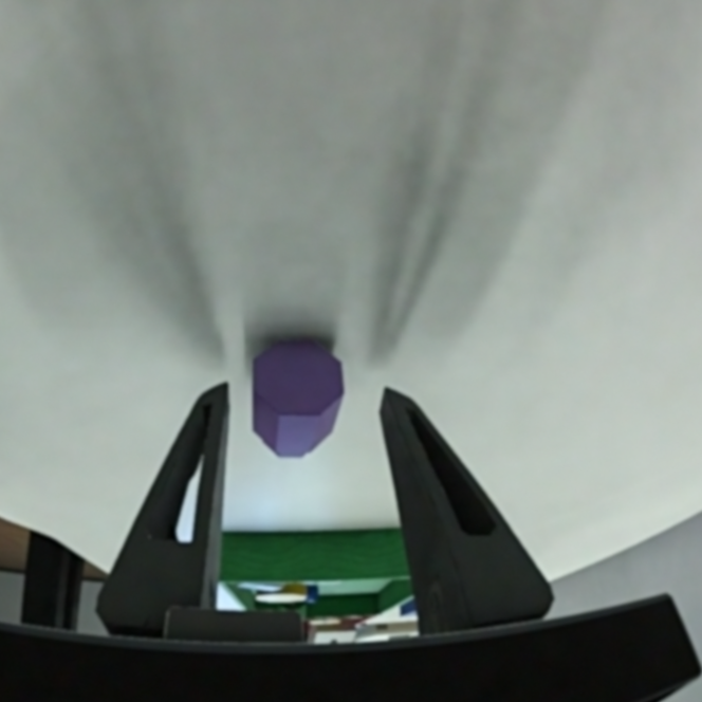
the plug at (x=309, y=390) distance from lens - 11.5 cm
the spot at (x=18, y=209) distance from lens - 7.9 cm
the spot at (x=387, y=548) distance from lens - 26.6 cm
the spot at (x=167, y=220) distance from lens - 9.0 cm
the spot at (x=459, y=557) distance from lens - 7.4 cm
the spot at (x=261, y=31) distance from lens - 6.3 cm
